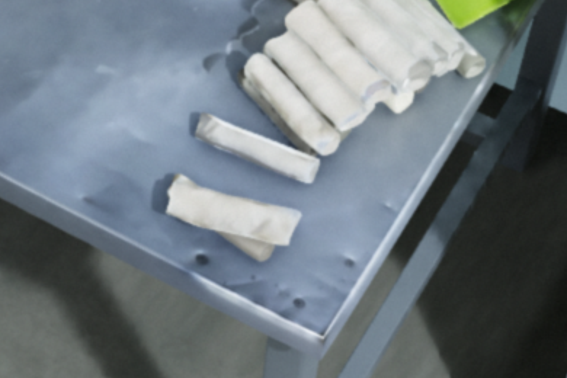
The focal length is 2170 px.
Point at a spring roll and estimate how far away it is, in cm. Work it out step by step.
Position in the image: (326, 42)
Edges: (295, 8), (383, 100)
Size in pixels = √((383 - 295)² + (100 - 8)²) = 127 px
True size ≈ 10.0 cm
Distance = focal length × true size / size in pixels = 2170 × 10.0 / 127 = 170.9 cm
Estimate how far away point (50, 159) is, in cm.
168.9
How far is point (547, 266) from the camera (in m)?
2.39
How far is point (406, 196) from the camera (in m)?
1.69
